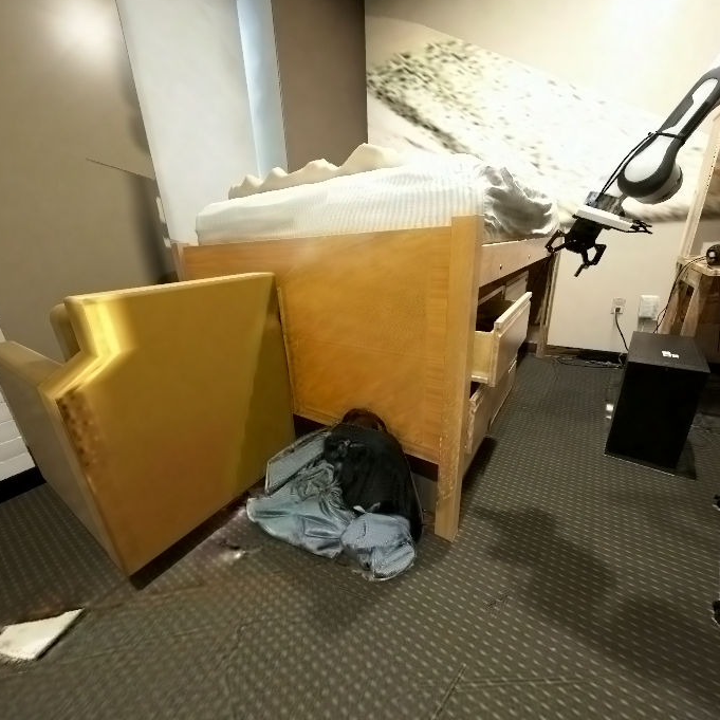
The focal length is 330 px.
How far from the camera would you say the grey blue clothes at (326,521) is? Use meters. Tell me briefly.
The depth is 1.114m.
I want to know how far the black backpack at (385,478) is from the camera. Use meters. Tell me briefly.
I'd say 1.107m.
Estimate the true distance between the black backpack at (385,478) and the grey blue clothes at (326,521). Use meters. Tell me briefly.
~0.257m
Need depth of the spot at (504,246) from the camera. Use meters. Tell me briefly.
Estimated at 1.070m.
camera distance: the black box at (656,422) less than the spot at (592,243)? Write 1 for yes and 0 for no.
0
